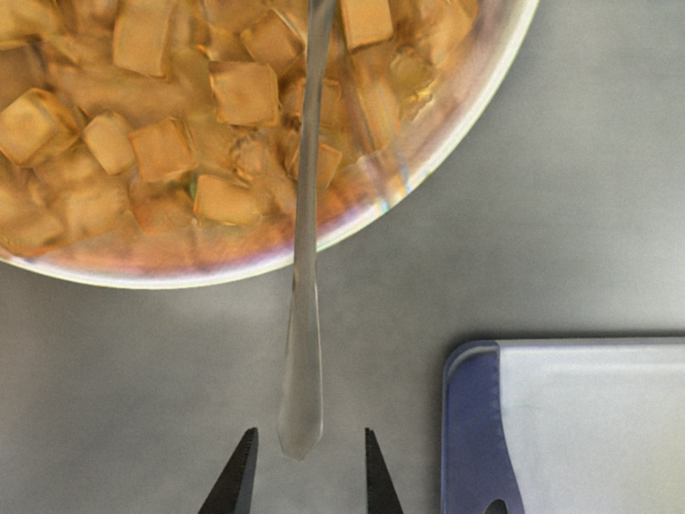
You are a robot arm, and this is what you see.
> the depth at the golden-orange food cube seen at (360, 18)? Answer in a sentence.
The golden-orange food cube seen at (360, 18) sits 0.166 m from the camera.
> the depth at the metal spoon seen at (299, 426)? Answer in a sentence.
The metal spoon seen at (299, 426) sits 0.167 m from the camera.
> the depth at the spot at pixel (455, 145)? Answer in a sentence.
The spot at pixel (455, 145) sits 0.162 m from the camera.
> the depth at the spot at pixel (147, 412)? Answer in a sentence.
The spot at pixel (147, 412) sits 0.225 m from the camera.
